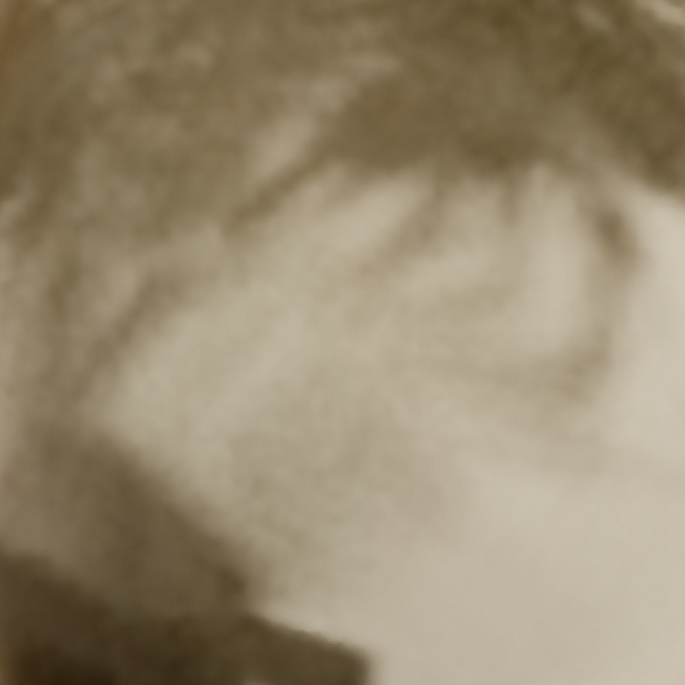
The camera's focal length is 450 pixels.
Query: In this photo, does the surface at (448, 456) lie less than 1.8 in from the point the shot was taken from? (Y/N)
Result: N
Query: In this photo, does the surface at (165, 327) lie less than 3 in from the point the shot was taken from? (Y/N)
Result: N
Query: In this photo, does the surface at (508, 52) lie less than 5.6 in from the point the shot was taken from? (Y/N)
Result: Y
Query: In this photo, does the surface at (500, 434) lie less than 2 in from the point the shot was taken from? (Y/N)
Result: N
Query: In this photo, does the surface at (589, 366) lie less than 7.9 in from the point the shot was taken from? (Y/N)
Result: Y
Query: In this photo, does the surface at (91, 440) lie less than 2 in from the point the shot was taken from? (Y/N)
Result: N
